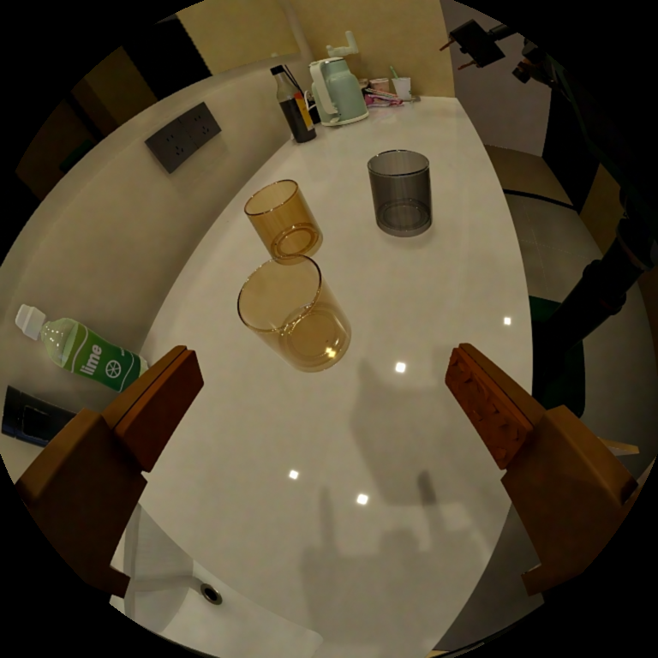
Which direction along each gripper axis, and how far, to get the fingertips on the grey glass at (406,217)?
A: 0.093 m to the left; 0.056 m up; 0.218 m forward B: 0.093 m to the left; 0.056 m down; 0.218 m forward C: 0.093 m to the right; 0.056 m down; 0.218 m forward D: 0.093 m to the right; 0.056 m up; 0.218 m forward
D

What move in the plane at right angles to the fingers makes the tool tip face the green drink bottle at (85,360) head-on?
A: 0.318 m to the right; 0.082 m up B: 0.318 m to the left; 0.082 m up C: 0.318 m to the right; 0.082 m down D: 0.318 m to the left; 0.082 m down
D

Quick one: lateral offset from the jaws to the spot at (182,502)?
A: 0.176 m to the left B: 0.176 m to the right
A

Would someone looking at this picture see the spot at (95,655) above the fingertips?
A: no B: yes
A

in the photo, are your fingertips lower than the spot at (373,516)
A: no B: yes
A

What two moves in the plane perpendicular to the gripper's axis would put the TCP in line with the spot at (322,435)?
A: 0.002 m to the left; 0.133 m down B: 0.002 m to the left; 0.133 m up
A

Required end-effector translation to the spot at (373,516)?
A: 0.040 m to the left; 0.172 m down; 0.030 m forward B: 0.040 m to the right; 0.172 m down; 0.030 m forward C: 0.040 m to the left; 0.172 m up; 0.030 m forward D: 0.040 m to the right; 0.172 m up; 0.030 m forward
B

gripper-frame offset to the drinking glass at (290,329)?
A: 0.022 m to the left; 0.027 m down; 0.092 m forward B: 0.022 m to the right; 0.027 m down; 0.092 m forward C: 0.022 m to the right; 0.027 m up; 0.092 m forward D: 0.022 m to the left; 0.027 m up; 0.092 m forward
A

